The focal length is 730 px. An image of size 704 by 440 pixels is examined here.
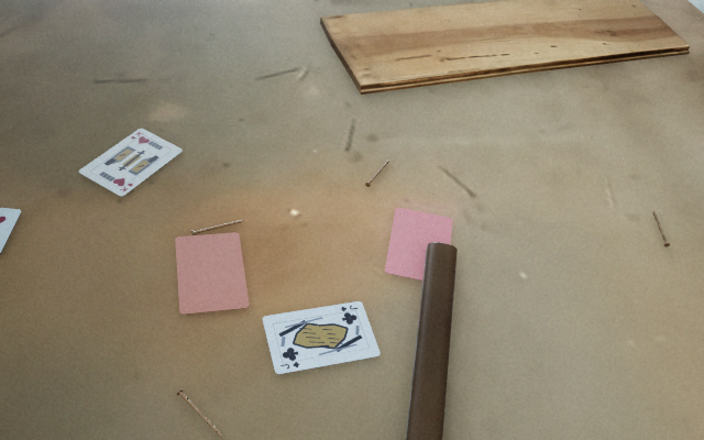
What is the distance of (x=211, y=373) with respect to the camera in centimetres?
56.3

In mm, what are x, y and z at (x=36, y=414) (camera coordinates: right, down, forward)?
(-227, 140, 524)

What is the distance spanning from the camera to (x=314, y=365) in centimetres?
57.5

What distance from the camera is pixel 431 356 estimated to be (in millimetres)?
569

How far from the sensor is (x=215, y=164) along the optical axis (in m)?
0.730

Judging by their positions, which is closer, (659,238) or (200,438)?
(200,438)

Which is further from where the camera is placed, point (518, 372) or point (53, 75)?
point (53, 75)

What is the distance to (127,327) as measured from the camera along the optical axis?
1.915 ft

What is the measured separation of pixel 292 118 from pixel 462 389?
1.192 ft

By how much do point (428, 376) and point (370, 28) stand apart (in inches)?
20.49

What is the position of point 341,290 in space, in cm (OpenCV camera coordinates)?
(-0.9, 6.2, 63.5)

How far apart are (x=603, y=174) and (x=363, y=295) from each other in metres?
0.326

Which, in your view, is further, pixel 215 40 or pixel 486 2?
pixel 486 2

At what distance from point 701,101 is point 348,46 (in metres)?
0.449

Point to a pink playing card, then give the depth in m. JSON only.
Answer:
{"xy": [206, 268], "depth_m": 0.632}

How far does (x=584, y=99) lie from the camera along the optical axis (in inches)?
34.88

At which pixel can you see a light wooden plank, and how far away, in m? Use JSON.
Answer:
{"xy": [494, 52], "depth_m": 0.919}

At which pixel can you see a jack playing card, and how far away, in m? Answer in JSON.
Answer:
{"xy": [300, 334], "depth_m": 0.594}

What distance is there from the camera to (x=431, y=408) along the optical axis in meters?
0.537

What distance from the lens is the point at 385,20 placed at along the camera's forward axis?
3.095 ft
